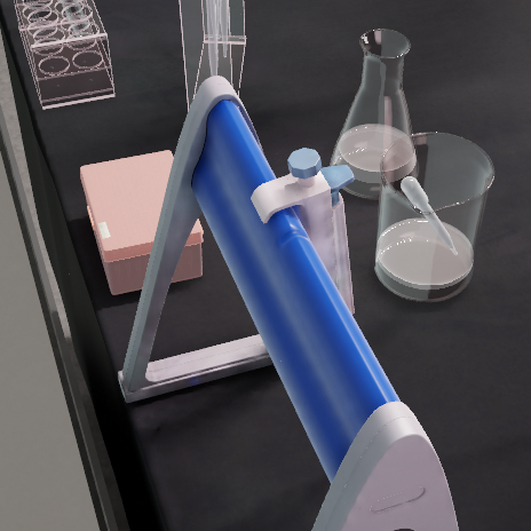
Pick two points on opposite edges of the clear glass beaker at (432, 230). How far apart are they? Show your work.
Physical span ≈ 14.4 cm
Opposite edges: (428, 301), (439, 131)
Span in pixels = √((439 - 428)² + (301 - 131)²) = 170 px
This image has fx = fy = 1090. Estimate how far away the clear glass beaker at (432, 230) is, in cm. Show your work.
Distance from the camera = focal length · physical span / span in pixels = 1090 · 14.4 / 170 = 92.3 cm
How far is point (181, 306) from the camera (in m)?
0.927
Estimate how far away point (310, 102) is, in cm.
113.5
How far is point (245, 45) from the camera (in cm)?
120.7
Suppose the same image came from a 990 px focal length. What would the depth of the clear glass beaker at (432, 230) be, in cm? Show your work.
Distance from the camera = focal length · physical span / span in pixels = 990 · 14.4 / 170 = 83.9 cm
